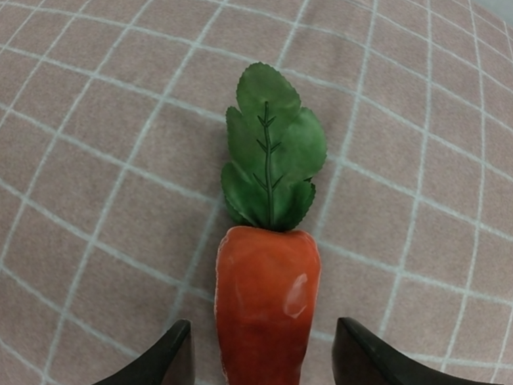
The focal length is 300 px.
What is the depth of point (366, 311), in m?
0.121
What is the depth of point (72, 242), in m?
0.123
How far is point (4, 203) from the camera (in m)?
0.125
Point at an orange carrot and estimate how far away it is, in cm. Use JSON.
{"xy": [270, 288], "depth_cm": 8.9}
